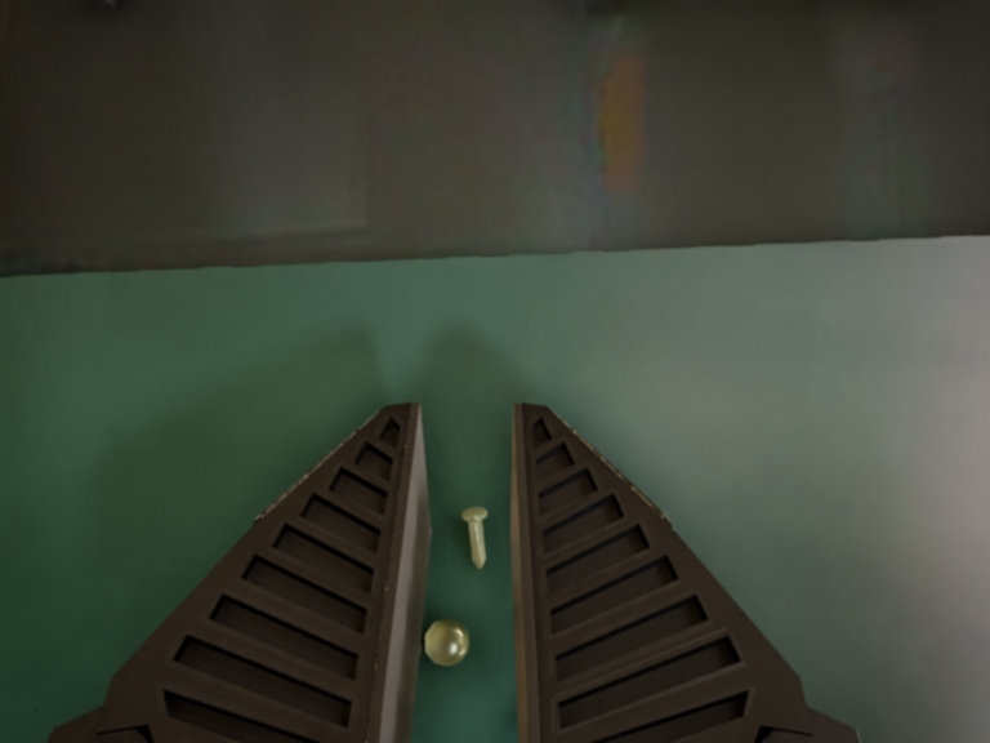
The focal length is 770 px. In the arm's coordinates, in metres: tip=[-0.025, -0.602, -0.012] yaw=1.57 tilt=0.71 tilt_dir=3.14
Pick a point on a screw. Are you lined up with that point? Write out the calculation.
Screw: pixel (477, 512)
Going straight down, the gripper lands at: (472, 458)
Offset right in the image ≈ 0.001 m
Offset up in the image ≈ -0.008 m
Image right, in the arm's axes = (cos(yaw), sin(yaw)) = (cos(1.57), sin(1.57)) = (0.001, 1.000)
Image up, in the arm's axes = (-sin(yaw), cos(yaw)) = (-1.000, 0.001)
Move = offset right · image right + offset up · image up = 0.001 · (0.001, 1.000) + (-0.008) · (-1.000, 0.001) = (0.008, 0.001) m
Goal = tip + move = (-0.025, -0.602) + (0.008, 0.001) = (-0.017, -0.601) m
Distance to move = √(0.008² + 0.001²) = 0.008 m
Lined up (within 0.02 m)? 0.008 < 0.02, so yes
